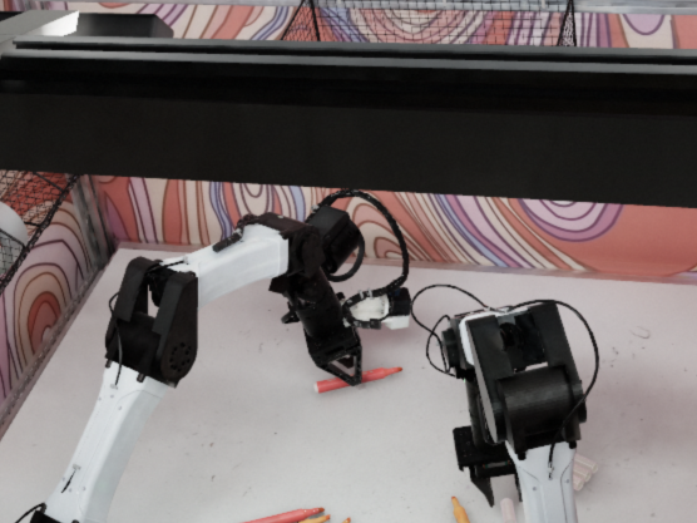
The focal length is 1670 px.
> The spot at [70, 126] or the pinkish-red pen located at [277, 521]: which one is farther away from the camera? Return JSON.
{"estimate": "pinkish-red pen located at [277, 521]"}
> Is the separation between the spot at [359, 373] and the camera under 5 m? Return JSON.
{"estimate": true}
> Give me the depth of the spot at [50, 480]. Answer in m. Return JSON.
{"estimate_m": 2.21}
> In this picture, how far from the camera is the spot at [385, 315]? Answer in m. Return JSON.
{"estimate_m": 2.19}
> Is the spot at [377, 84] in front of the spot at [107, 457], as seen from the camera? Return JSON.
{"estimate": true}
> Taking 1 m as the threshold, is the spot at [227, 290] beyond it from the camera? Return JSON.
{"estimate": true}
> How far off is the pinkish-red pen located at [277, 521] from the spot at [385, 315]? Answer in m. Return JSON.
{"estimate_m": 0.31}
